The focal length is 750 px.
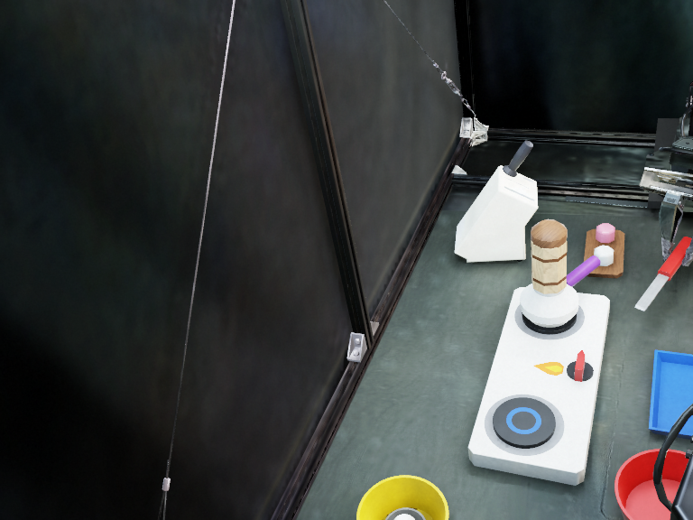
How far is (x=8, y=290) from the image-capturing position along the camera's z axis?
1.568 feet

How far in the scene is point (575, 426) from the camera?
0.867 m

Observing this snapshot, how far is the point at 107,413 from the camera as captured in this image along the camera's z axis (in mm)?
578

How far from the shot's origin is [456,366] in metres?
1.006

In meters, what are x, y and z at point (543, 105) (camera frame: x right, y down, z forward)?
(0.373, -0.292, 1.414)

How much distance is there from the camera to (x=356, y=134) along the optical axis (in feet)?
3.218

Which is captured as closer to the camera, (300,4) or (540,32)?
(300,4)

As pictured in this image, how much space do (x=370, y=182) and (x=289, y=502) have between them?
0.438 metres

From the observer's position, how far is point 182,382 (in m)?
0.668

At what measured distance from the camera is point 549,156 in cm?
138.1

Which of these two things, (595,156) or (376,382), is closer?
(376,382)

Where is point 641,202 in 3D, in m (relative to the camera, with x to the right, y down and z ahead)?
(0.481, -0.094, 1.221)

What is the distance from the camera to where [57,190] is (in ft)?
1.666

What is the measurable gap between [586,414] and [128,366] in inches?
21.43

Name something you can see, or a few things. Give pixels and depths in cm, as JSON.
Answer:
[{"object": "pot", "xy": [551, 308], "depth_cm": 96.9}, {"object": "white slotted block", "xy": [497, 210], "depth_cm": 110.0}, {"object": "toy sharpening steel", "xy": [511, 170], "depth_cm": 111.5}, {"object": "wooden octagonal cylinder", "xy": [548, 276], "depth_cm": 94.9}, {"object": "stove", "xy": [525, 381], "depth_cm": 93.3}, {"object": "red handled utensil", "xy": [662, 279], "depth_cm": 99.6}]

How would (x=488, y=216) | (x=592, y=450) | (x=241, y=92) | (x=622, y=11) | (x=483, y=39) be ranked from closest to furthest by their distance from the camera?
(x=241, y=92), (x=592, y=450), (x=488, y=216), (x=622, y=11), (x=483, y=39)

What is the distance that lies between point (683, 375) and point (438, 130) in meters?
0.597

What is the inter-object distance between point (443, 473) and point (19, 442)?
20.42 inches
